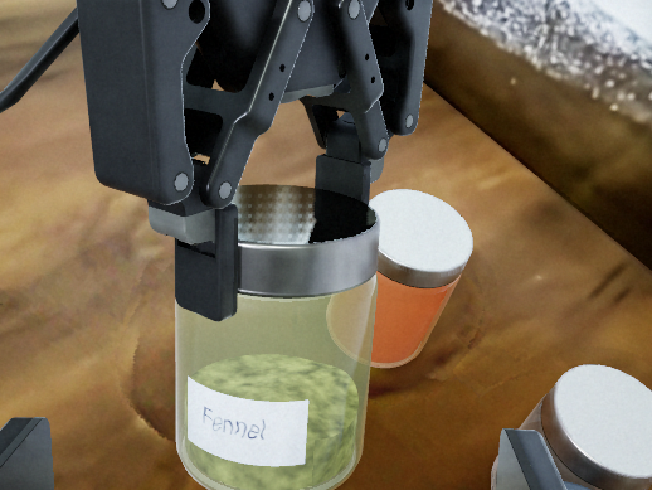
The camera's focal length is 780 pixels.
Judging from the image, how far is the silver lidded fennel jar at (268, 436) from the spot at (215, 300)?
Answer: Approximately 5.3 cm.
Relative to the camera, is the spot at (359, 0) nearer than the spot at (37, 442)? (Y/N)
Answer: N.
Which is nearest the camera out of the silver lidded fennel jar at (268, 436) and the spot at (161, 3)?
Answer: The spot at (161, 3).
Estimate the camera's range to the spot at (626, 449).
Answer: Approximately 42.0 cm.
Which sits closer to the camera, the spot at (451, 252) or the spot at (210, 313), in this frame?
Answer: The spot at (210, 313).
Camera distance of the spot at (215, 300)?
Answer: Approximately 24.1 cm.
